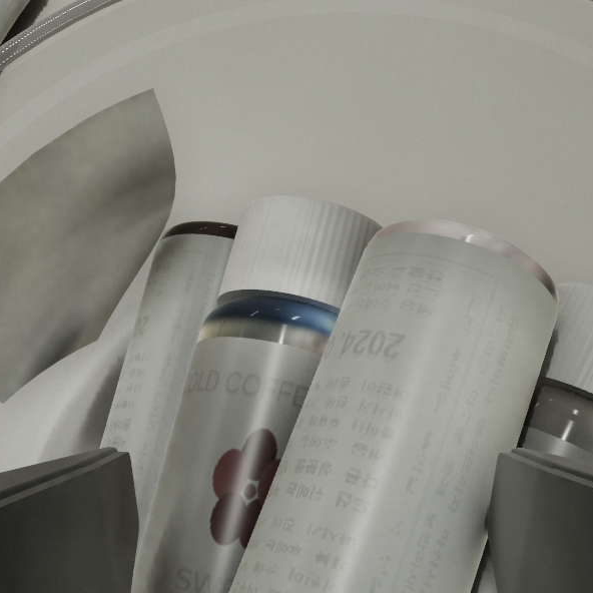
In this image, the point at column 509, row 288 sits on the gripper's right.
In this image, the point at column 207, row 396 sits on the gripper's left.
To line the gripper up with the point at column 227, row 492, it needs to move 1.0 centimeters left.
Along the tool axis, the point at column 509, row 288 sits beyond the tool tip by 1.8 centimeters.
